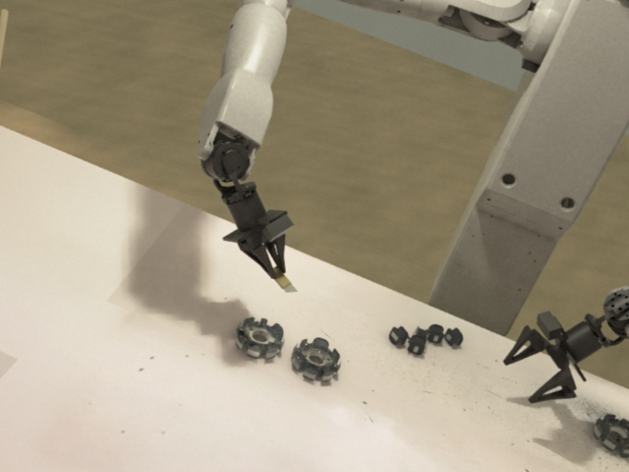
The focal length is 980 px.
- Checking: how far is the dark grey ring located at 602,428 from my camera right now in meters? No need to be exact. Format: JSON
- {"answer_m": 1.8}
- the depth at the spot at pixel 257,2 in meters? No need to be exact. Format: JSON
- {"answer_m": 1.7}
- Tell me the distance from the viewpoint to the spot at pixel 462,250. (Unit: meters) No need to be exact. Format: JSON
- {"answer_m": 2.0}
